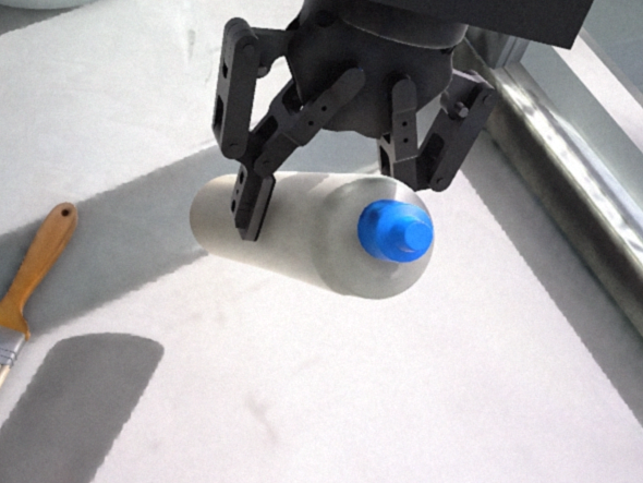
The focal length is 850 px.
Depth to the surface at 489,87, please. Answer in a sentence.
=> The scene depth at the surface at 489,87 is 418 millimetres.
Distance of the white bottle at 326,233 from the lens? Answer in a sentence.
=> The estimated depth of the white bottle at 326,233 from the camera is 361 millimetres.
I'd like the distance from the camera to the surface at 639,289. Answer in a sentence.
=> The camera sees the surface at 639,289 at a depth of 673 millimetres.
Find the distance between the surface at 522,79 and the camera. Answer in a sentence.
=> Relative to the camera, the surface at 522,79 sits at a depth of 759 millimetres.
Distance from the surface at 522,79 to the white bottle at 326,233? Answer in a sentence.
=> The real-world distance between the white bottle at 326,233 and the surface at 522,79 is approximately 457 millimetres.
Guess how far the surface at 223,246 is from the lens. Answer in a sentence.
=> Measured from the camera, the surface at 223,246 is 506 millimetres away.
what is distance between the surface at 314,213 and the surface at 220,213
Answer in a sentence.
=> The actual distance between the surface at 314,213 and the surface at 220,213 is close to 136 millimetres.
